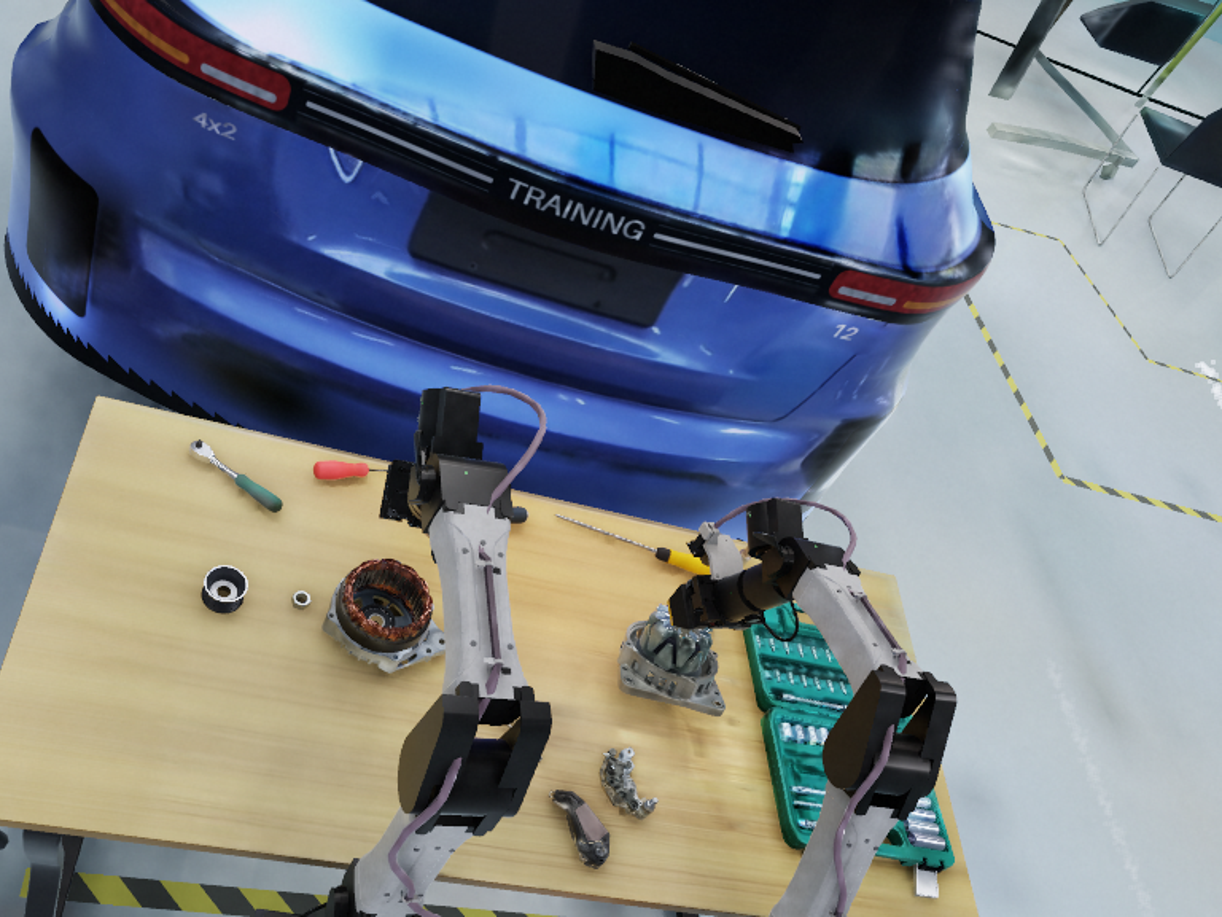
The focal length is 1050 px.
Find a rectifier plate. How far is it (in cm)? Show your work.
Location: (627, 793)
Edges: (608, 751), (642, 819)
Size in the image = √((642 - 608)² + (819 - 751)²) = 76 px
Physical size ≈ 9.3 cm
Depth = focal length × physical size / size in the image = 1050 × 9.3 / 76 = 128.5 cm
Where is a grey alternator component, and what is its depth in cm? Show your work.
Location: (665, 663)
Edges: (620, 646), (717, 671)
Size in the image = √((717 - 620)² + (671 - 646)²) = 100 px
Physical size ≈ 14.0 cm
Depth = focal length × physical size / size in the image = 1050 × 14.0 / 100 = 147.0 cm
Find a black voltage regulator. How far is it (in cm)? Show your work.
Location: (579, 830)
Edges: (568, 791), (601, 864)
Size in the image = √((601 - 568)² + (864 - 791)²) = 80 px
Physical size ≈ 9.4 cm
Depth = focal length × physical size / size in the image = 1050 × 9.4 / 80 = 123.4 cm
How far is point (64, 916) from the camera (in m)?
1.740
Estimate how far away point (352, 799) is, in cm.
124.4
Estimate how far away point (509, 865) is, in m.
1.254
